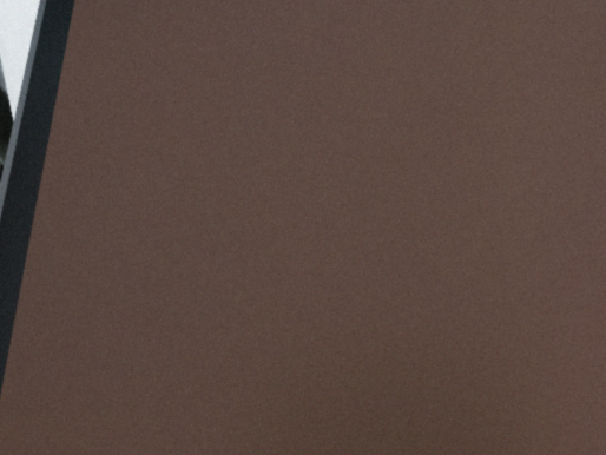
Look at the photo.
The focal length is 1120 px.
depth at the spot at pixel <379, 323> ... 10 centimeters.
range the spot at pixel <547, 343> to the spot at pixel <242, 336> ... 3 centimeters.
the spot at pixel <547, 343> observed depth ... 10 centimeters.
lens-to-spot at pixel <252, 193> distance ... 12 centimeters.
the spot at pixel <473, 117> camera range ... 12 centimeters.
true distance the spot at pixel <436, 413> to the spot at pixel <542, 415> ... 1 centimeter.
